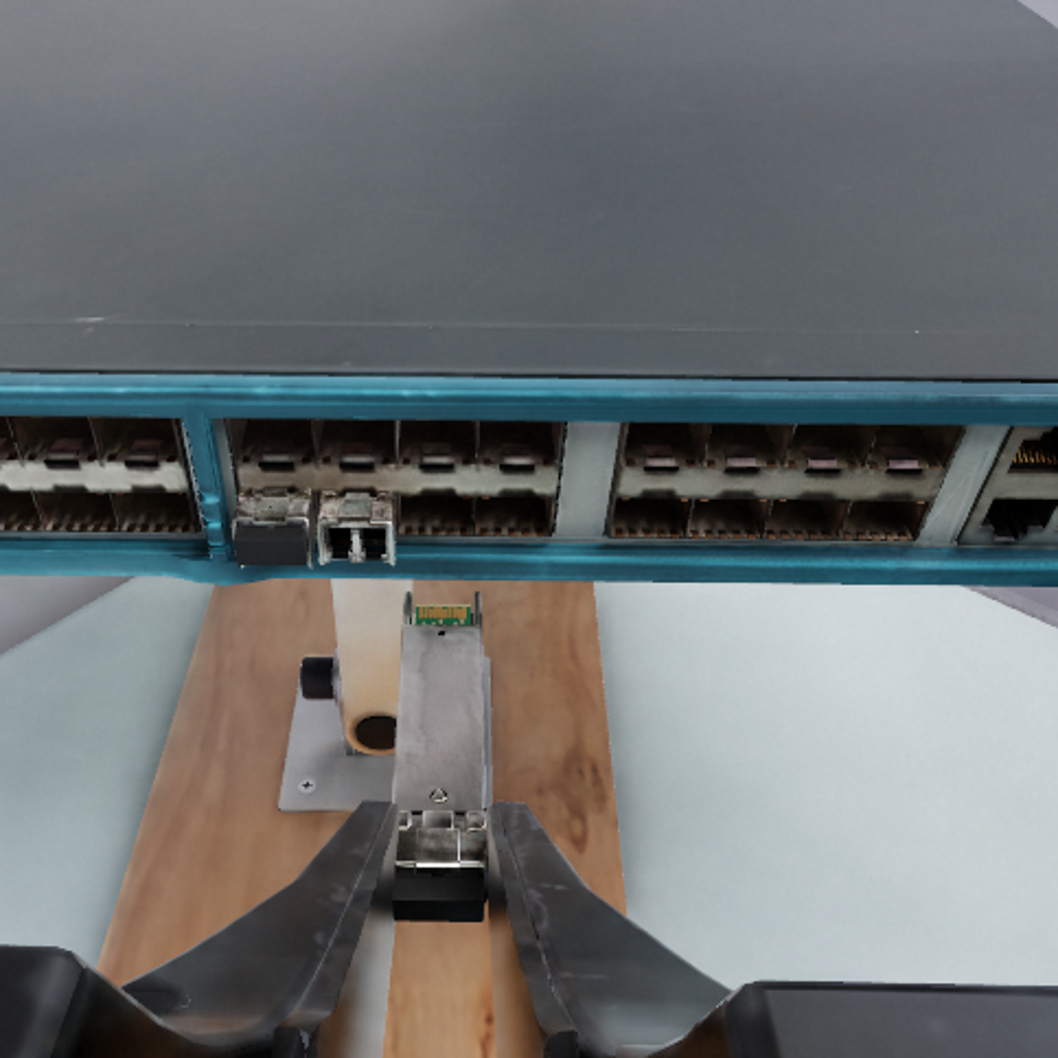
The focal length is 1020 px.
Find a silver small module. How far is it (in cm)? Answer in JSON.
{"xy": [450, 682], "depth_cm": 15.8}
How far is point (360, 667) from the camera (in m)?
0.41
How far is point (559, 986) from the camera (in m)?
0.08
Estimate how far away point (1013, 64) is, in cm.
28.6
